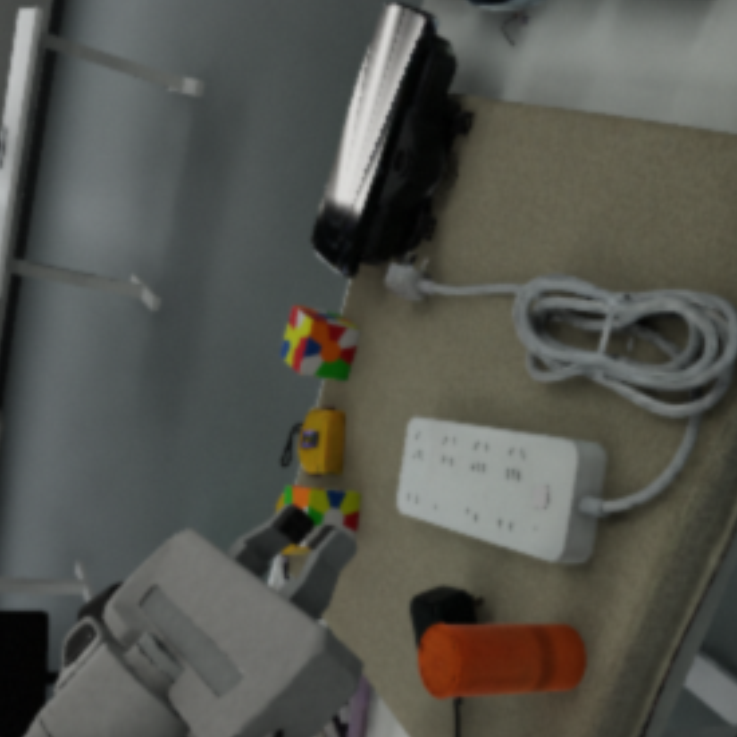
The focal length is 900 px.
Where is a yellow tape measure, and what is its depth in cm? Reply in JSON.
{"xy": [325, 446], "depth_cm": 90.9}
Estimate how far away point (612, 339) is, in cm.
61.0
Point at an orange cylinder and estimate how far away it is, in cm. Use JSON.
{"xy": [550, 649], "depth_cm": 58.9}
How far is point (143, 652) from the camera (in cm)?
46.0
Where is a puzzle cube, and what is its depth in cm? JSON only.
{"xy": [322, 339], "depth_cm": 89.5}
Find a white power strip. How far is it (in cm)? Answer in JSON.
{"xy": [513, 483], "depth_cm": 64.2}
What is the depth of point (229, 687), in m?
0.42
